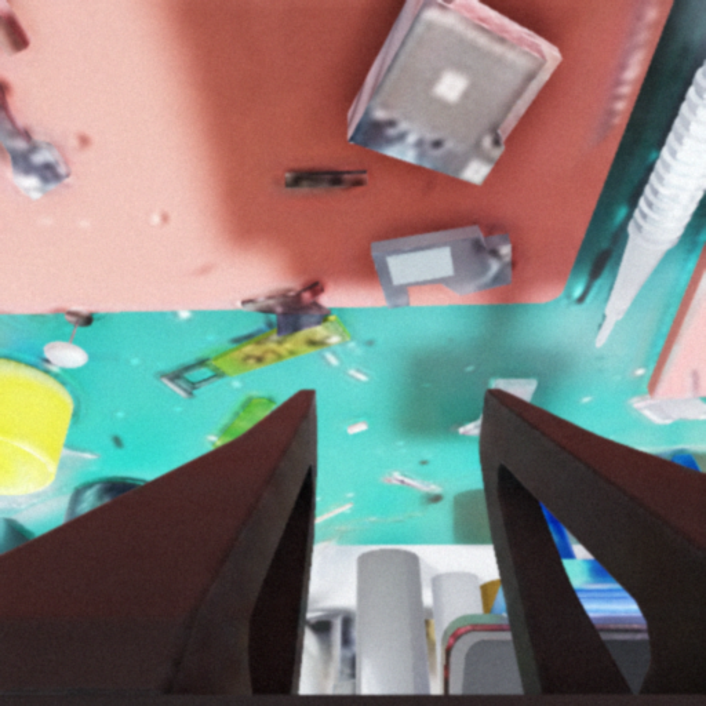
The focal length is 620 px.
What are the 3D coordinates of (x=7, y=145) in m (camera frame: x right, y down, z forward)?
(-0.066, -0.040, 0.119)

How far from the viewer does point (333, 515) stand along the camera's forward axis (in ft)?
0.877

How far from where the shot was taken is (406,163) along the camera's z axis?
0.125 m

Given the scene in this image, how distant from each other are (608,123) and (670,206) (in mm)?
24

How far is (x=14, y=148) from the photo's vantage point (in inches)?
4.69

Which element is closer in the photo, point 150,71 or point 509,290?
point 150,71

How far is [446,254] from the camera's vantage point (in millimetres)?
138

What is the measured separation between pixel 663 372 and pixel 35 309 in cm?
17.5

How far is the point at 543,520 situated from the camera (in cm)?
9.9

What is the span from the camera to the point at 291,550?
3.76 inches

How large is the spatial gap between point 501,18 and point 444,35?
0.50 inches

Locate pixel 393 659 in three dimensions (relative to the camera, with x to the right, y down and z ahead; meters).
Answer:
(0.018, 0.134, 0.271)

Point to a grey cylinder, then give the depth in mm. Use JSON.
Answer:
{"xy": [397, 637], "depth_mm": 277}

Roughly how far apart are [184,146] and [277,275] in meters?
0.038

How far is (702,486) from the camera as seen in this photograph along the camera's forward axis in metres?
0.061

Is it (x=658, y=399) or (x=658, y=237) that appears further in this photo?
(x=658, y=399)

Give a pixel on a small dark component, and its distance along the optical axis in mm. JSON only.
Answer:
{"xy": [299, 301], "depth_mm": 155}

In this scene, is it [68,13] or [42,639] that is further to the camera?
[68,13]

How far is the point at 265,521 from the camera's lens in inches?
2.40
